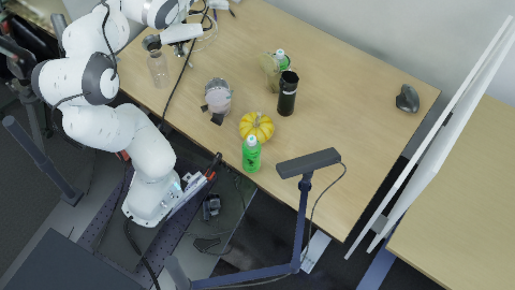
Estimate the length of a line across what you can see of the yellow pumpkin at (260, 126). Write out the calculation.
Real size: about 12.5 cm
Edge pixels: (240, 121), (273, 130)
Size in the image = sqrt((273 - 240)^2 + (130 - 121)^2) = 34 px
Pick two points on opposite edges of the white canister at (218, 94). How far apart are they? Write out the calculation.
Real size: about 13.0 cm
Edge pixels: (217, 112), (220, 78)
Size in the image = sqrt((220 - 217)^2 + (112 - 78)^2) = 34 px
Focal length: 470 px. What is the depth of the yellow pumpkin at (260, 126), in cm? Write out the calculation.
Depth = focal length * real size / size in the image = 470 * 12.5 / 34 = 172.8 cm
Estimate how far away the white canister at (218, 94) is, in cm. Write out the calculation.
Depth = focal length * real size / size in the image = 470 * 13.0 / 34 = 179.7 cm
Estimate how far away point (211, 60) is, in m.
1.986
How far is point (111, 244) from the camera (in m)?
1.525
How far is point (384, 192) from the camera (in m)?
2.357
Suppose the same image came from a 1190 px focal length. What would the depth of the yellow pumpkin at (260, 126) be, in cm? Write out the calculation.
Depth = focal length * real size / size in the image = 1190 * 12.5 / 34 = 437.5 cm
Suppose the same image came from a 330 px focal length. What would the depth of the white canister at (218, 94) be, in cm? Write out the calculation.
Depth = focal length * real size / size in the image = 330 * 13.0 / 34 = 126.2 cm
